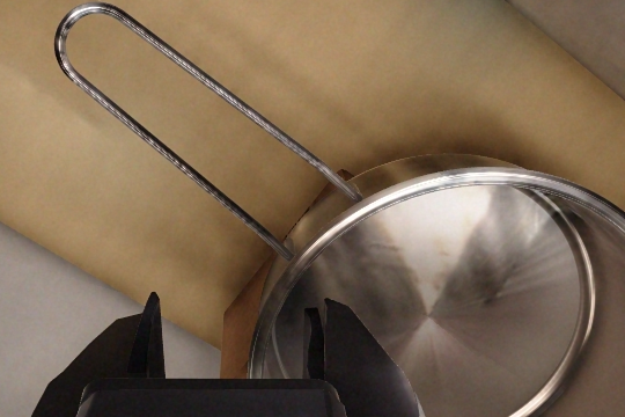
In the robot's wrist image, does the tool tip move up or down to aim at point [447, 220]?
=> up
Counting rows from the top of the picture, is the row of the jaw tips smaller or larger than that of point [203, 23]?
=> larger
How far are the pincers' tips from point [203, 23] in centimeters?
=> 9.4cm
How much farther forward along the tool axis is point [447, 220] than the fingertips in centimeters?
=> 2.8cm
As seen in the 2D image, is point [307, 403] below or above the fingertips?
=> below
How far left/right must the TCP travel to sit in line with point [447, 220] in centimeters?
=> right 5.5cm
